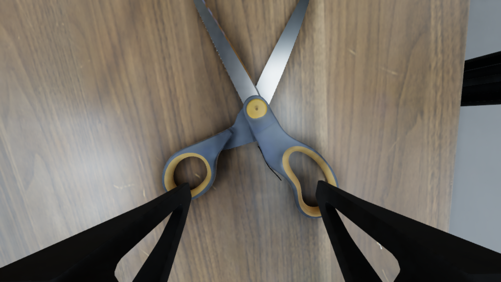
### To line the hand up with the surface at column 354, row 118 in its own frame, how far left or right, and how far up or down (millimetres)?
85 millimetres right and 40 millimetres up

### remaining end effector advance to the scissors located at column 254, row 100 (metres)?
Approximately 0.032 metres

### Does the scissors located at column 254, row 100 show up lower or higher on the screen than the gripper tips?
Higher

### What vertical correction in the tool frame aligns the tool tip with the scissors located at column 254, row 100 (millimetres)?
56 millimetres up

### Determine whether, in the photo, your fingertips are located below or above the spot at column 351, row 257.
Above

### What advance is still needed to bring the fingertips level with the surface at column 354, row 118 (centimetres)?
Approximately 3.9 centimetres

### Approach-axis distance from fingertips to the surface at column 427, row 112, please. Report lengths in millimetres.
Approximately 38 millimetres

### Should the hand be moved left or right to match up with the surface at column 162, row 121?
Left

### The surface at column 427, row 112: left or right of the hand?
Right

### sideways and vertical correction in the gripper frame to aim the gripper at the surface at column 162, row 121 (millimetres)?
77 millimetres left and 36 millimetres up

